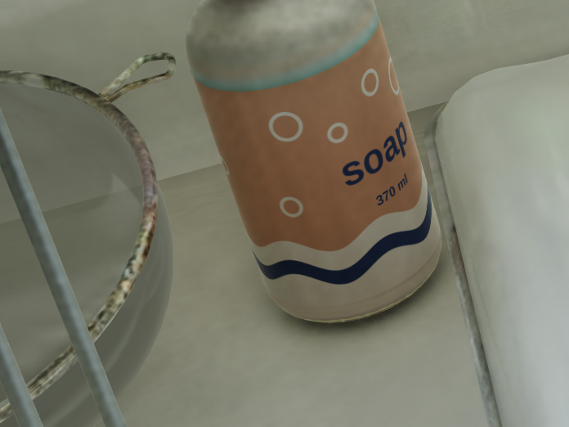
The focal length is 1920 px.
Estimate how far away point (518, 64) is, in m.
0.82
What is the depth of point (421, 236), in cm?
67.8
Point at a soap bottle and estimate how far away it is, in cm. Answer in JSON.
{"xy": [303, 83], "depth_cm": 63.2}
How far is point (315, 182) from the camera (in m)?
0.65
